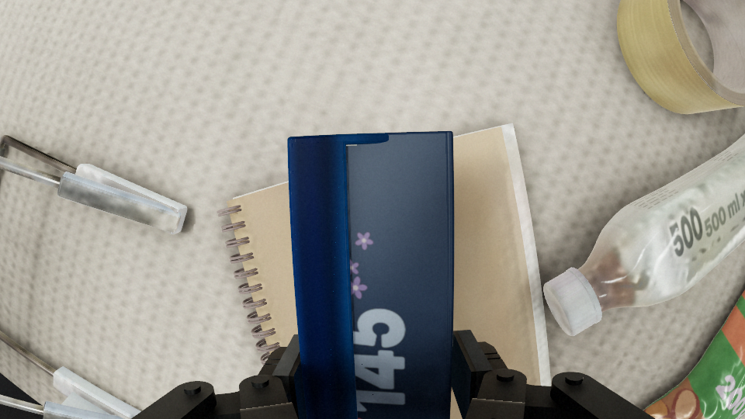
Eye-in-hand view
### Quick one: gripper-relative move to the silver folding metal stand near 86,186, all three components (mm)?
left by 145 mm, then up by 66 mm, then forward by 32 mm

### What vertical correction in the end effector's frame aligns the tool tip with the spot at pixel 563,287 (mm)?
up by 16 mm

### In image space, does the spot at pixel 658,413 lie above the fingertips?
nope

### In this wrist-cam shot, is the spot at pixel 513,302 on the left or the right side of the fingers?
right

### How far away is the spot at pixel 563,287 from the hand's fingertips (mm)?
96 mm

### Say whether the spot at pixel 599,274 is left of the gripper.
nope

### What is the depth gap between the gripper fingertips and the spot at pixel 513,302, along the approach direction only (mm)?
61 mm

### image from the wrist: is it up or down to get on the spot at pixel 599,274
up

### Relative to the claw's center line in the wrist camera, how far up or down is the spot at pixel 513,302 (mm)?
up by 3 mm

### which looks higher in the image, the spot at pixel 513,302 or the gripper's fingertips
the spot at pixel 513,302

